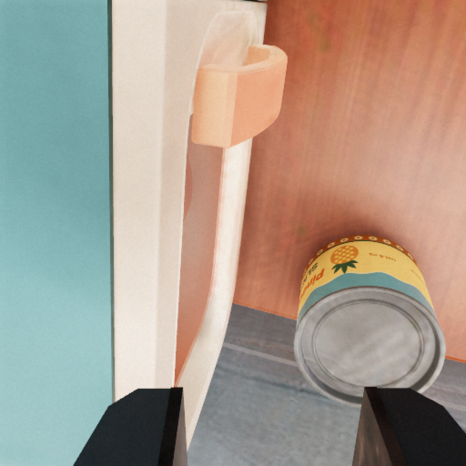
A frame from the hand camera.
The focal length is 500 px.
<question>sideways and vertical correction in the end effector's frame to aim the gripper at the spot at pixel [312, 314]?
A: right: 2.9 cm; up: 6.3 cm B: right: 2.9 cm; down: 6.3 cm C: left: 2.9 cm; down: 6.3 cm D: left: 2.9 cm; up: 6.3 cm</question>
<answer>B</answer>
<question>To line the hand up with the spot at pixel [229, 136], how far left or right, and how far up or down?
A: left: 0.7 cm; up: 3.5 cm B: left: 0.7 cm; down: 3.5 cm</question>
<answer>A</answer>
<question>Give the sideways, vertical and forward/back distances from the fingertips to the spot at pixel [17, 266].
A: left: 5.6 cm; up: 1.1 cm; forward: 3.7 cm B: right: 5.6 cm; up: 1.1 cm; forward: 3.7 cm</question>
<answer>A</answer>
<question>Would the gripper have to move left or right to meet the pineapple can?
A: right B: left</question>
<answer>A</answer>
